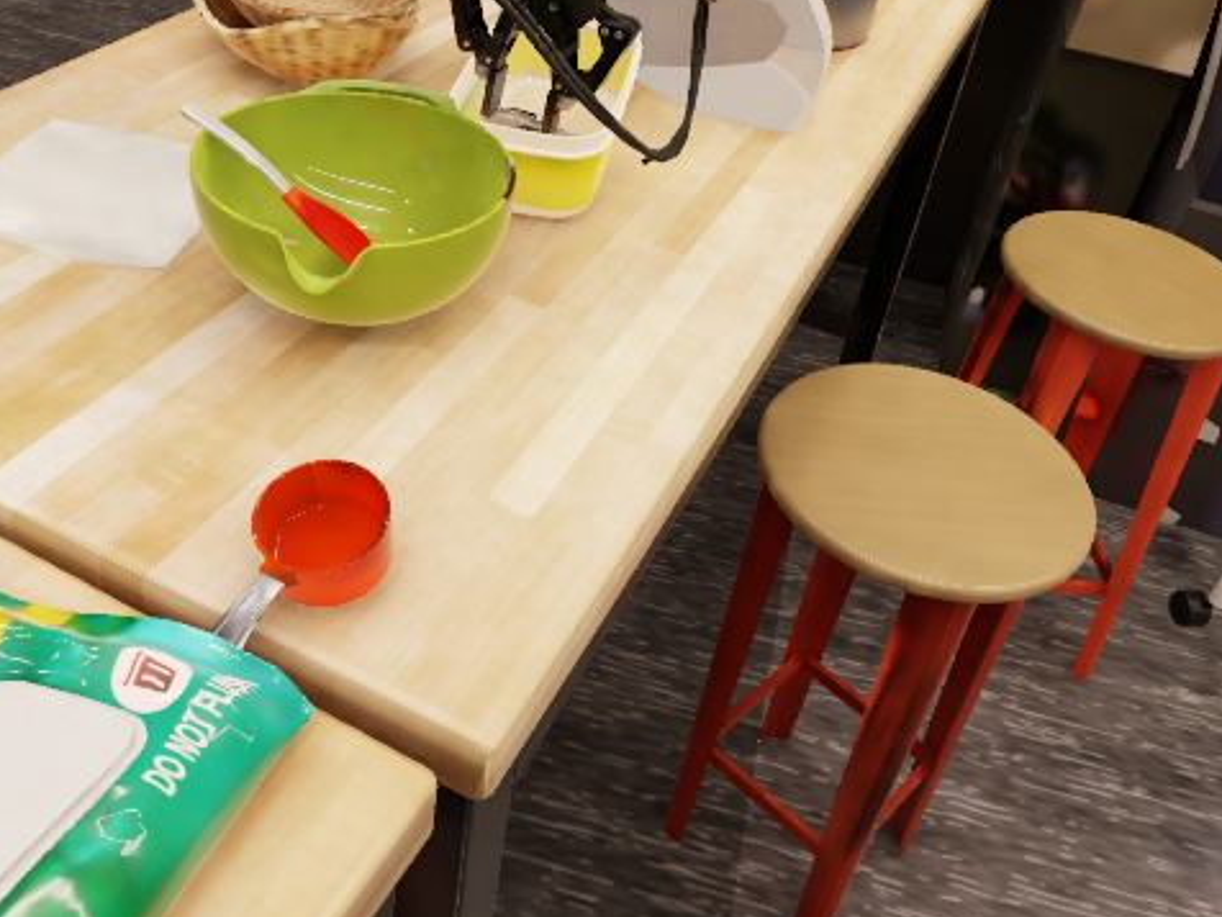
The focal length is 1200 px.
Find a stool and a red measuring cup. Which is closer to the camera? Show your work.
Stool: at (892, 435), depth ≈ 122.4 cm
Red measuring cup: at (327, 540), depth ≈ 56.4 cm
Compare the depths: 56.4 < 122.4
Answer: red measuring cup
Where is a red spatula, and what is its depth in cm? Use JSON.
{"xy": [332, 232], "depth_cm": 73.4}
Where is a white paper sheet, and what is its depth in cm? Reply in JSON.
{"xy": [39, 204], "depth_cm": 77.3}
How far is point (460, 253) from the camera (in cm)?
66.4
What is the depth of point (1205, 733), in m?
1.801
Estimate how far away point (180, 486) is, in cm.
59.3
